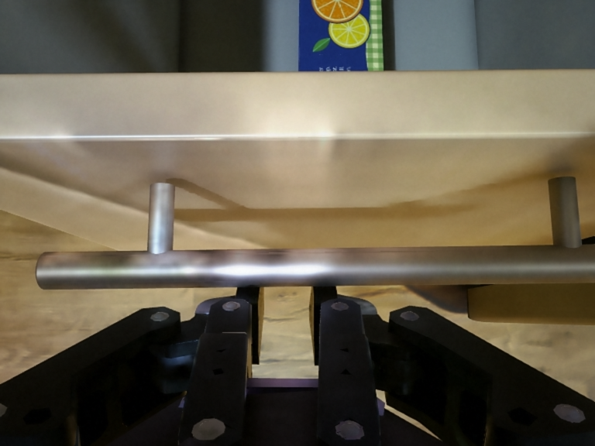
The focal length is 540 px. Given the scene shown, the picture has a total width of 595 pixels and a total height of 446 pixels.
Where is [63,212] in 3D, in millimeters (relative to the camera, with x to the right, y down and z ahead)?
(-103, -5, 239)

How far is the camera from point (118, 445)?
4.17 inches

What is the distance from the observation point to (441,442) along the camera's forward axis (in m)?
0.109

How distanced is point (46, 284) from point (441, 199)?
145mm

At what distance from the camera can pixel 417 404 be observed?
14.7cm

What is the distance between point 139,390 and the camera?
153mm

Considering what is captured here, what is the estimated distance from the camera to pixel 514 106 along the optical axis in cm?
14.1

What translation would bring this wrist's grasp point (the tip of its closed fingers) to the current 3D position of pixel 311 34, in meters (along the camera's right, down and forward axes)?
(0.013, -0.153, 0.173)

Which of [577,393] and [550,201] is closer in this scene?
[577,393]

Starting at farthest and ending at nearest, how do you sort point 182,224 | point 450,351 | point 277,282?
point 182,224 > point 277,282 > point 450,351

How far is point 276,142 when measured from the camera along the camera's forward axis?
143 millimetres

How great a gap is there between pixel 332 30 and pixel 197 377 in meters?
0.311

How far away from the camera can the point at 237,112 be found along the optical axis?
0.464ft

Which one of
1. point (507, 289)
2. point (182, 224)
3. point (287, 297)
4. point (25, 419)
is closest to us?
point (25, 419)

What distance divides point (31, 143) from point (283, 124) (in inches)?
2.64

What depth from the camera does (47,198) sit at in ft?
0.692

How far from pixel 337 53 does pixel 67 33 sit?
193 mm

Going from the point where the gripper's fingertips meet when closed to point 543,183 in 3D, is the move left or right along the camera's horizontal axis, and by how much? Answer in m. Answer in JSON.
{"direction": "right", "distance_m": 0.089}

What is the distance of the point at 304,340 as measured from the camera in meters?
0.809

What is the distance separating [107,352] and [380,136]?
86 mm

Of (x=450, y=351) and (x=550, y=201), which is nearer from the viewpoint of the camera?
(x=450, y=351)

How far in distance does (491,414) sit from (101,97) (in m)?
0.120

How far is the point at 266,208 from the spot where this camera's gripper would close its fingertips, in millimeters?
45

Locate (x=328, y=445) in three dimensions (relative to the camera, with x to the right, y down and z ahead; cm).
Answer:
(0.5, 3.9, 9.5)

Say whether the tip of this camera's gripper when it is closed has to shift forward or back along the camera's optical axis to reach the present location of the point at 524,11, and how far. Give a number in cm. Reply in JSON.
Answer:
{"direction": "forward", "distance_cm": 13.6}

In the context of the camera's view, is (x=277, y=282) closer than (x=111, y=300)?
Yes

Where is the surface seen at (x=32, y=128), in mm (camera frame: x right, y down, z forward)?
(-69, -25, 141)
